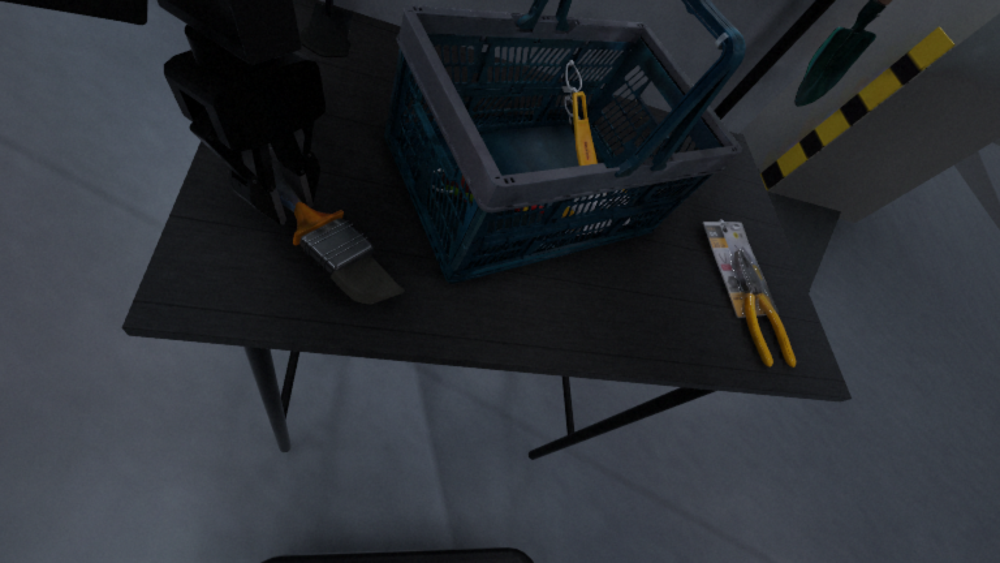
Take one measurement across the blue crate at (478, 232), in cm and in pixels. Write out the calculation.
Actual size: about 35.9 cm
Opposite edges: (388, 146), (730, 132)
Size in the image = sqrt((730 - 388)^2 + (146 - 132)^2) = 342 px
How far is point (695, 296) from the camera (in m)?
0.55
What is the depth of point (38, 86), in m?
1.29
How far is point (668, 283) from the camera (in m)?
0.55
